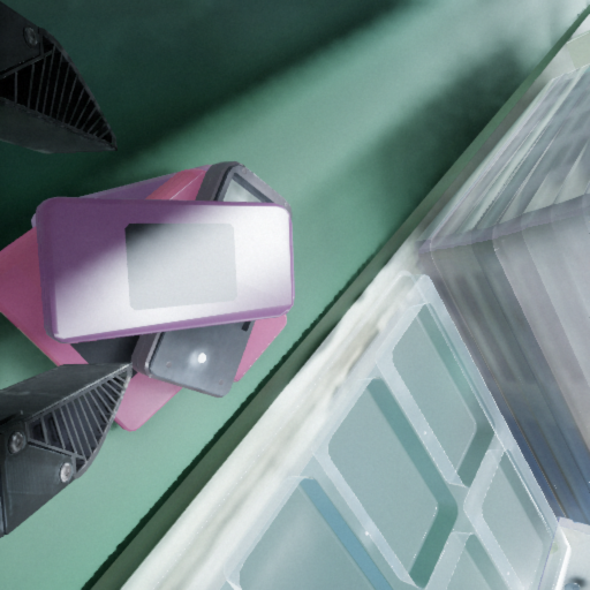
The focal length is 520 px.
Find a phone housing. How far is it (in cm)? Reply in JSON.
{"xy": [99, 282], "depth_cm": 19.8}
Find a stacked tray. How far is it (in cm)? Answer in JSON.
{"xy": [580, 322], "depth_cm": 36.8}
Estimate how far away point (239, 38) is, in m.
0.369
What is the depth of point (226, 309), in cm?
23.0
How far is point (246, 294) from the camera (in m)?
0.235
